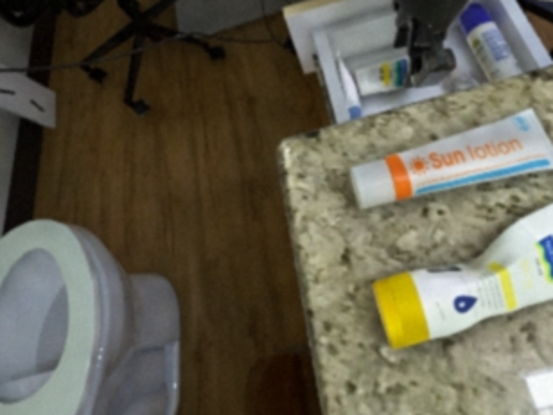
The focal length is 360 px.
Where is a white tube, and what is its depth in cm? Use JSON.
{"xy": [525, 151], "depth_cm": 27.3}
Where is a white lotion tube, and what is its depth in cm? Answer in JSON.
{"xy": [552, 266], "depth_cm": 24.4}
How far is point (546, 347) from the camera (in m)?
0.24
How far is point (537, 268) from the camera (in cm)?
24.0
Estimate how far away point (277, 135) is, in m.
1.29
